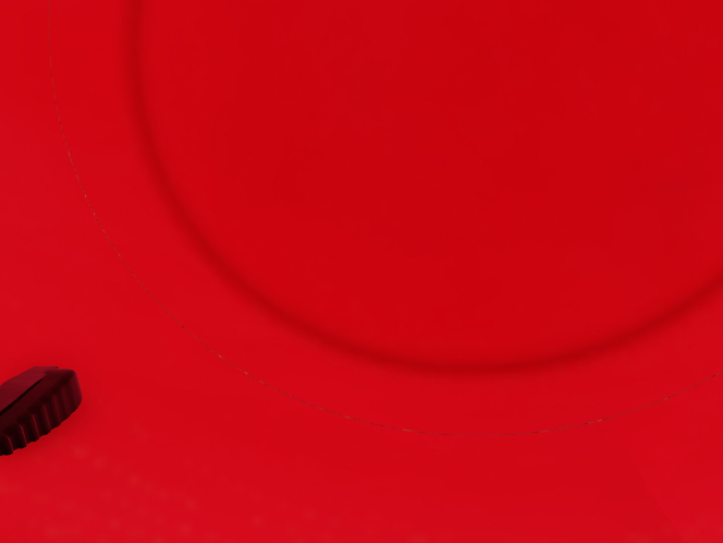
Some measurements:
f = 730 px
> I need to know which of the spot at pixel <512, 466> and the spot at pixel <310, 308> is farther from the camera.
the spot at pixel <310, 308>
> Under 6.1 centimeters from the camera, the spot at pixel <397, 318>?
nope
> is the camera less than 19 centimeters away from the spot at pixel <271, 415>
yep
